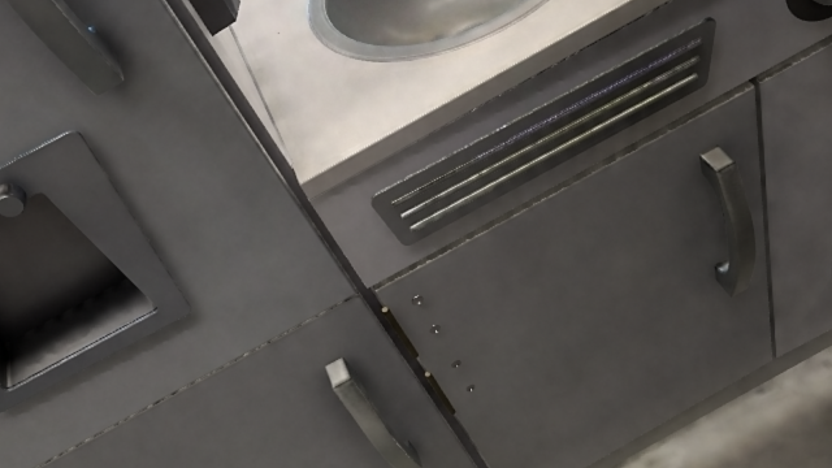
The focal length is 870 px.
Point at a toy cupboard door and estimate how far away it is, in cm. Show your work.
Location: (657, 278)
Endpoints: (439, 399), (762, 221)
Span in pixels = √((762 − 439)² + (399 − 221)²) = 369 px
Actual span ≈ 22.1 cm
Distance = focal length × actual span ÷ span in pixels = 870 × 22.1 ÷ 369 = 52.1 cm
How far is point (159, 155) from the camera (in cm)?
36.5
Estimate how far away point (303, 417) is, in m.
0.516
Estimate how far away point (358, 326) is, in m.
0.480
